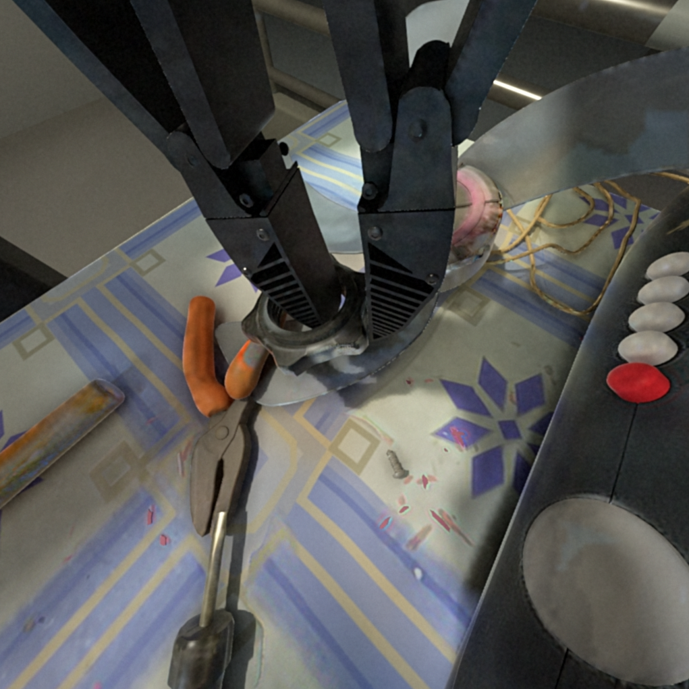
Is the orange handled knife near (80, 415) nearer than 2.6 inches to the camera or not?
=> No
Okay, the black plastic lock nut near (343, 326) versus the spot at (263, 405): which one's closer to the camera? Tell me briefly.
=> The black plastic lock nut near (343, 326) is in front.
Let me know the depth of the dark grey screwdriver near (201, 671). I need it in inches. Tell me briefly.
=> The camera is 3.8 inches from the dark grey screwdriver near (201, 671).
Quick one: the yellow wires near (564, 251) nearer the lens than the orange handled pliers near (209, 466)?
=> No
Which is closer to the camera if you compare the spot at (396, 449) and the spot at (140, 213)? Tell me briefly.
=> That's the spot at (396, 449).
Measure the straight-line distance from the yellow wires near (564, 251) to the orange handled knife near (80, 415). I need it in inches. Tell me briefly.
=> About 14.1 inches, straight-line.
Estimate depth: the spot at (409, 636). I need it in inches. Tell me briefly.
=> 4.5 inches.
